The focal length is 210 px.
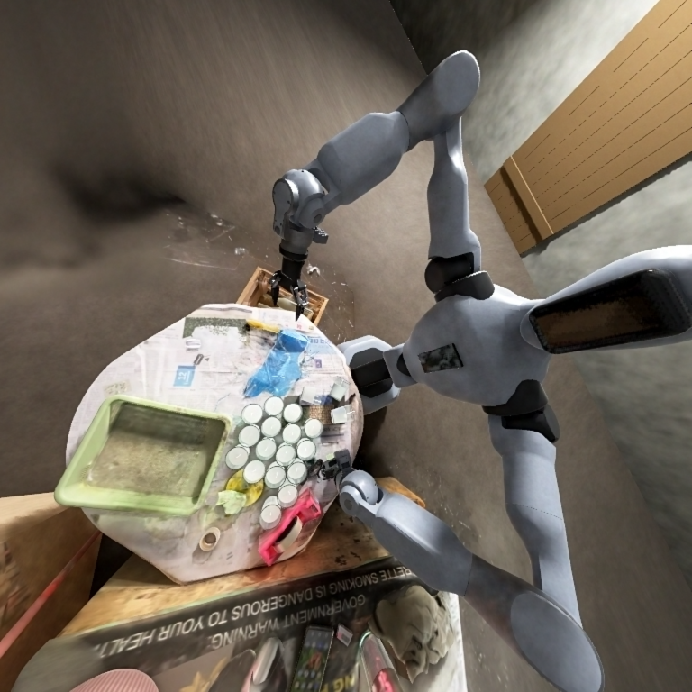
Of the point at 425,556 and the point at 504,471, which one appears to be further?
the point at 504,471

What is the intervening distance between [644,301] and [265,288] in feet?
5.31

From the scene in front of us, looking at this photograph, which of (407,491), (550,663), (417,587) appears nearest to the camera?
(550,663)

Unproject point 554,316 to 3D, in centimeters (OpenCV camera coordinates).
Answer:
(33.9, -4.8, 34.0)

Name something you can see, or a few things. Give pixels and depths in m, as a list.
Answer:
- blue mesh bag (289, 355): 0.881 m
- tall glass (368, 651): 0.543 m
- green plastic container (135, 452): 0.671 m
- pink tape dispenser (306, 503): 0.701 m
- tape roll (284, 545): 0.631 m
- khaki cloth (408, 633): 0.568 m

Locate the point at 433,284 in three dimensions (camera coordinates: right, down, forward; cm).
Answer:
(23.9, -16.8, 56.9)

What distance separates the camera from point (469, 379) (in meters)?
0.49

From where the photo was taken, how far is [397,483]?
1435 mm

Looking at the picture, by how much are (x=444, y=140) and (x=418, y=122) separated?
0.09m

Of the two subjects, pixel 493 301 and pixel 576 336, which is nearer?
pixel 576 336

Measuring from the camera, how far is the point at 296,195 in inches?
15.39

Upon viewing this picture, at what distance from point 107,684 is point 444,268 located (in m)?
1.10

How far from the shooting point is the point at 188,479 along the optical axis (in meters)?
0.69

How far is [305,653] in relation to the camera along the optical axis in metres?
0.53

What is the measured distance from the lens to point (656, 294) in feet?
0.82

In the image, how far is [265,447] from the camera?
73.6 cm

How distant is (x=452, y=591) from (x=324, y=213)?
0.76m

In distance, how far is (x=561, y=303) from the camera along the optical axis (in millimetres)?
331
